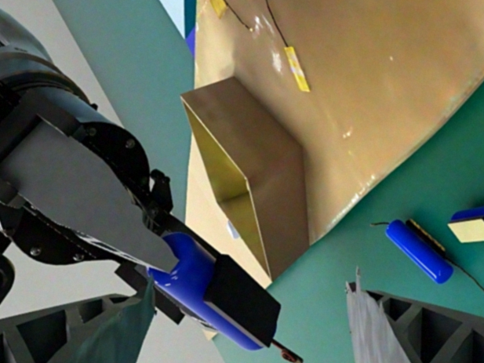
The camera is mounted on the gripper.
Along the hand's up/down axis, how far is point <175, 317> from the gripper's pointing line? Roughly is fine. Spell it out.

Down eight centimetres

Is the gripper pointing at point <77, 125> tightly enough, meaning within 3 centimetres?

No

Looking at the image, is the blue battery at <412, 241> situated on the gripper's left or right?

Right

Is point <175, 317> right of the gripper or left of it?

Left

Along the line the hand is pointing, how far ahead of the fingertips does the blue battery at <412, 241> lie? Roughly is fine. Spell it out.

Thirty-six centimetres

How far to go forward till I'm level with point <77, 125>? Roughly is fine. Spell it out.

Nine centimetres

